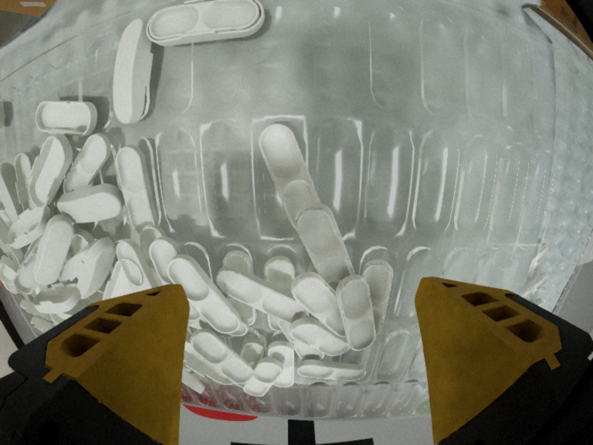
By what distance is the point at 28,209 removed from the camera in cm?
12.9

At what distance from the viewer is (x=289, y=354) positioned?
184mm

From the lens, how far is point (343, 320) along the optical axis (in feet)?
0.503

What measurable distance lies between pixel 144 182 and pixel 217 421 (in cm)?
186.0

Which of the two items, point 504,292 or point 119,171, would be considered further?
point 119,171

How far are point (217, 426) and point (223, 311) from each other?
1.908 meters

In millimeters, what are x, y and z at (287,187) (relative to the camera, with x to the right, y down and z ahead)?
(-5, -19, 142)

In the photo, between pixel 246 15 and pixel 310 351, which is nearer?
pixel 246 15

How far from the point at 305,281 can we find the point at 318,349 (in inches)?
2.53

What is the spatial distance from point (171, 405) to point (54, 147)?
170 mm

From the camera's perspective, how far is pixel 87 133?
0.125m

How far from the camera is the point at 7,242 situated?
0.407 feet

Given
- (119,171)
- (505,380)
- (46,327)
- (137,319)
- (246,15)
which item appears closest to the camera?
(505,380)

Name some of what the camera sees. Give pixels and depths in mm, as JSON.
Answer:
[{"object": "white shell", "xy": [49, 113], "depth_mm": 120}, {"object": "white insert", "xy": [188, 275], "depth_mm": 144}]

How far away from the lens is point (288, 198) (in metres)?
0.144

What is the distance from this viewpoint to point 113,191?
0.451 feet

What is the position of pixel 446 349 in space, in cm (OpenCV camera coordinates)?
(4.8, 4.1, 6.7)

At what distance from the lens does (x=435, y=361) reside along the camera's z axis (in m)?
0.073
